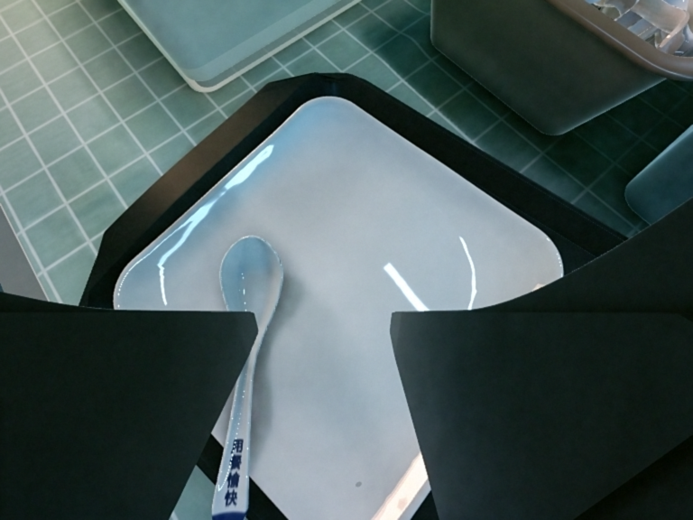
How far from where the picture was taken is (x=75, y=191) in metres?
0.22

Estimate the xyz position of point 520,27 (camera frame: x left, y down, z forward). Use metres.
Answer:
(-0.126, -0.168, 0.174)

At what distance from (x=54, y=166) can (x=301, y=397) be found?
0.31 meters

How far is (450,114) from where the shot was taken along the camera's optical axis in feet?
0.76

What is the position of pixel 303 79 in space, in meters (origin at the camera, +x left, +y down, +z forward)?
(0.036, -0.153, 0.204)

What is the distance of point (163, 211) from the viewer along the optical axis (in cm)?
17.1

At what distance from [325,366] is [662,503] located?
0.530ft

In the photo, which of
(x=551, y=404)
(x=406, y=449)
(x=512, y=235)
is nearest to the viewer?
(x=551, y=404)

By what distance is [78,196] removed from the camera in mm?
218

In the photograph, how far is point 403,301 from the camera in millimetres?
175

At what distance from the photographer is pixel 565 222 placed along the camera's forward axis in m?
0.19

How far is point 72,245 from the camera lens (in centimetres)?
20.6

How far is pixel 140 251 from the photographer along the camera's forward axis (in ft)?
0.56

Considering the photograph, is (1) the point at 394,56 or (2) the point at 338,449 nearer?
(2) the point at 338,449

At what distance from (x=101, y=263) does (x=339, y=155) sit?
0.622ft

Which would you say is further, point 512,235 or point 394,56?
point 394,56

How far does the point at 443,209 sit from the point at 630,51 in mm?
123
